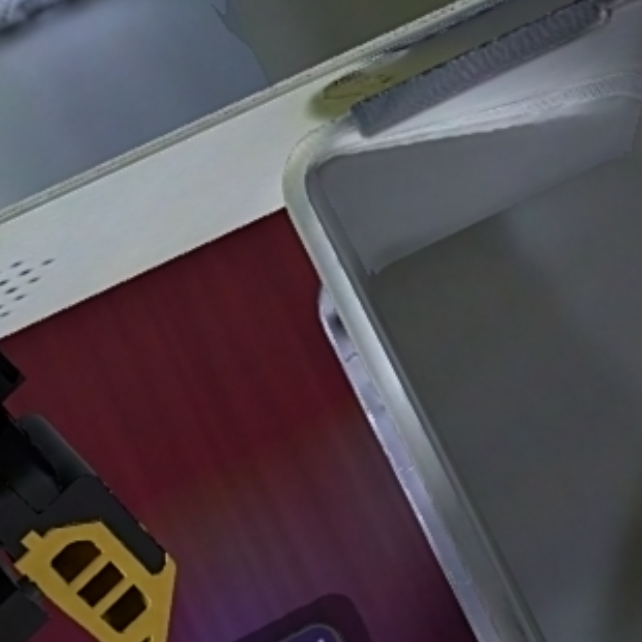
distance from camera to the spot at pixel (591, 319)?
768 millimeters
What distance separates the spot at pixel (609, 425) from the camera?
756 millimeters
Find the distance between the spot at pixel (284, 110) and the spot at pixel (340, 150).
31 millimeters
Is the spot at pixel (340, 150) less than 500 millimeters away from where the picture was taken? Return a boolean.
False
